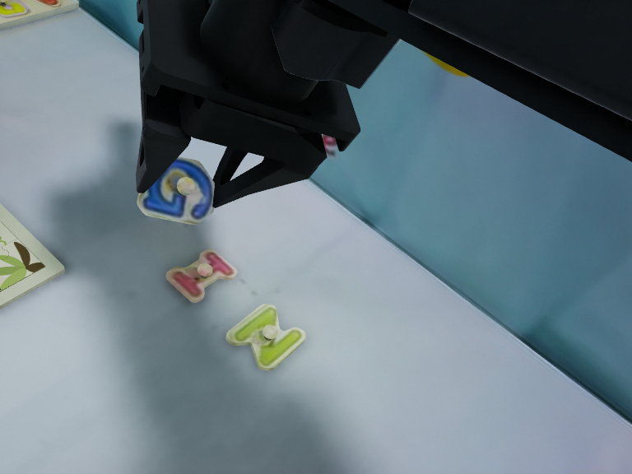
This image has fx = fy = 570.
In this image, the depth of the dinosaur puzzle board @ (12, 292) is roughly 35.4cm.
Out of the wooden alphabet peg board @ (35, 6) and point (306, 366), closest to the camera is point (306, 366).
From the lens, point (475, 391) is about 40.7cm away.
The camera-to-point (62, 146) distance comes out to 44.9cm.
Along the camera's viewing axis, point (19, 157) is 43.0cm out.
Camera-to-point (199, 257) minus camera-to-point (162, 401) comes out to 7.2cm.
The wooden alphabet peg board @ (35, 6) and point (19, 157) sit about 20.1cm from each other.
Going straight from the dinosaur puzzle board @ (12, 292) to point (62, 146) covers 14.3cm.
